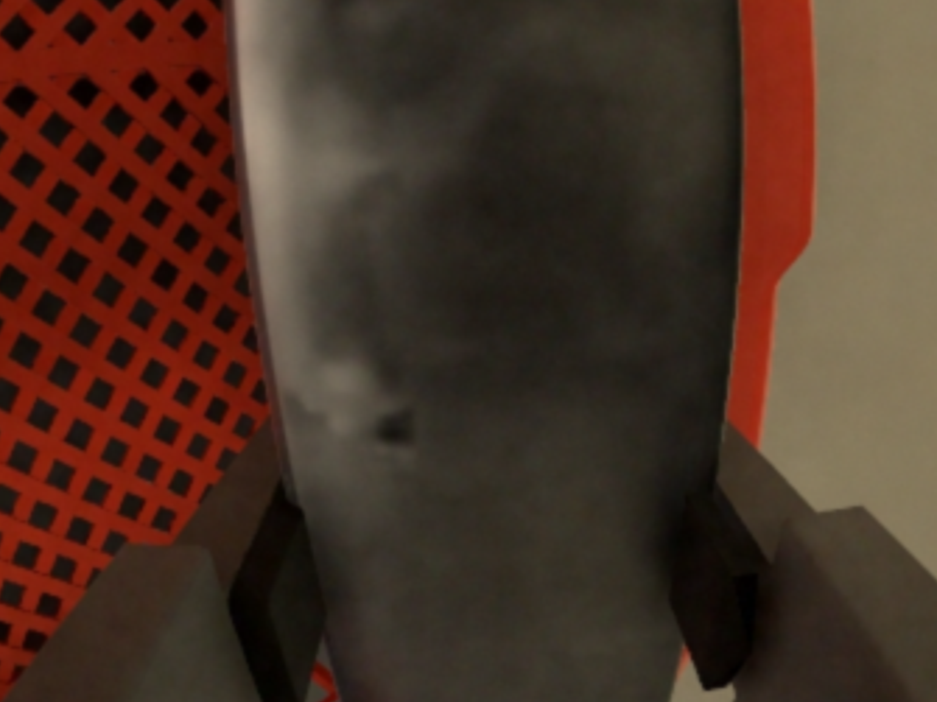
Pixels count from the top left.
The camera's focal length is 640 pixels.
How far forward of the tool tip is the red basket seen at column 34, row 65, along the tool axis? Reply in plain English.
Roughly 1.7 cm.
Left of the end effector or right of it, where's the red basket seen at column 34, row 65? Reply in plain English.
I'm going with left.
As seen by the hand camera, should the hand move up or down to line up on the red basket seen at column 34, row 65? Reply in plain English.
That's a move up.
